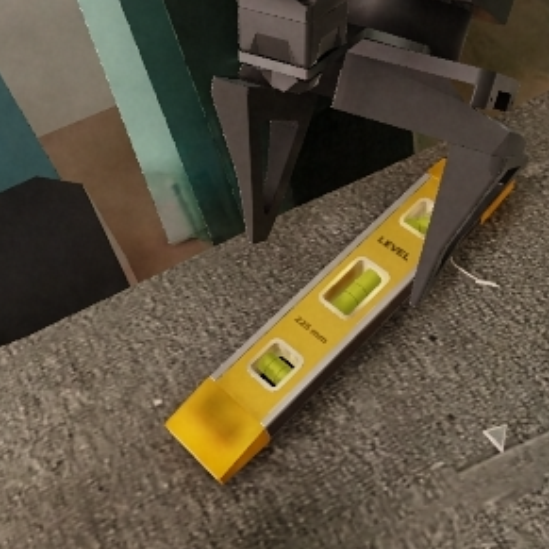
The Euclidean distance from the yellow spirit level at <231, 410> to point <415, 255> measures 0.123 m.
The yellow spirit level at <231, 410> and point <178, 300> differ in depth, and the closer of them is the yellow spirit level at <231, 410>.
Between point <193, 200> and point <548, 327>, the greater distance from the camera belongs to point <193, 200>.
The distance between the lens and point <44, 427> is 0.344 m.
